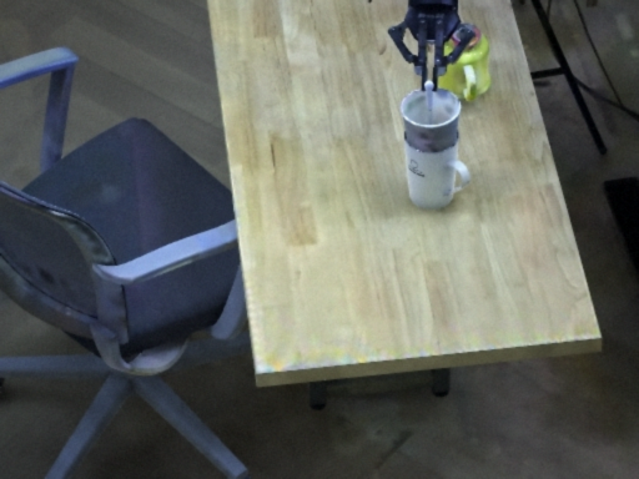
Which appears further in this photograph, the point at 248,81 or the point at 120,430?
the point at 120,430

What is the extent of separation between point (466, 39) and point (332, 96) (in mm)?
418

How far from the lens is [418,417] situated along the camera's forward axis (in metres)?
4.325

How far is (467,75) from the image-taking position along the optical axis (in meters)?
3.854

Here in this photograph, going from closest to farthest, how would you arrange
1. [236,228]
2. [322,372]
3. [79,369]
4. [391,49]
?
[322,372]
[236,228]
[391,49]
[79,369]

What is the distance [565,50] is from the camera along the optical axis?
5043mm

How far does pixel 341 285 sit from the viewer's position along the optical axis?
11.871 ft

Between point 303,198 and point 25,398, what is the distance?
2.915 ft

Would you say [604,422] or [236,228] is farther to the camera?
[604,422]

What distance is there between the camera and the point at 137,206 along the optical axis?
13.404 feet

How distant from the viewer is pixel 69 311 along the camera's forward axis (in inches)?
151.15

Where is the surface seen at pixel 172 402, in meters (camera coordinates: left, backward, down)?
(0.257, -4.206, 0.286)

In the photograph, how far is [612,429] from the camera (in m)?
4.289

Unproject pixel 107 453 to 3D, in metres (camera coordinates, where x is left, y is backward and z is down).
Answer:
(0.378, -4.287, 0.383)

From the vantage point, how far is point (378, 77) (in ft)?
12.986

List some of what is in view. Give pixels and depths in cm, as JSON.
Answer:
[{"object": "office chair", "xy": [79, 262], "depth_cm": 376.6}, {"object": "white mug", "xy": [438, 183], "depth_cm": 368.5}]

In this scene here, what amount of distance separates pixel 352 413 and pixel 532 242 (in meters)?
0.781

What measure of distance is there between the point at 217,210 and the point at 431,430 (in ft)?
1.930
